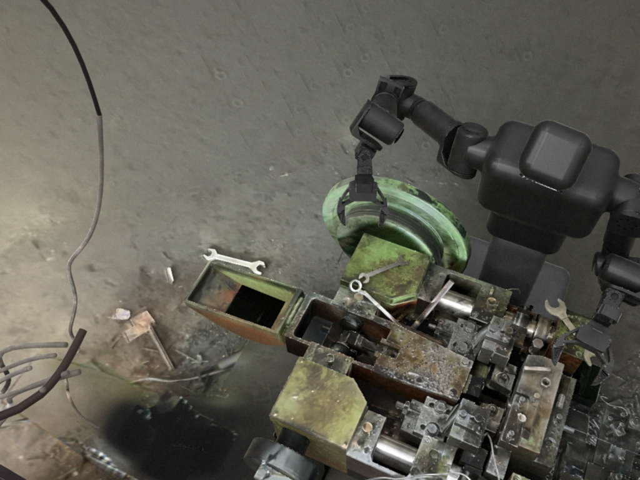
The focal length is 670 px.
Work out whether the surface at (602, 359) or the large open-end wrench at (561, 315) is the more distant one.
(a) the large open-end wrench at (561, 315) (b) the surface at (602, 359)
a
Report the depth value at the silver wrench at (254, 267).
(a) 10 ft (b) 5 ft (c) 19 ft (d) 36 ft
a
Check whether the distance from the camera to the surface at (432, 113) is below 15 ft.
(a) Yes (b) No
a
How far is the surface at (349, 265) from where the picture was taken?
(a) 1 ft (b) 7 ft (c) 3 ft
b
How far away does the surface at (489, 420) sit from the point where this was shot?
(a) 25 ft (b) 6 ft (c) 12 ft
b
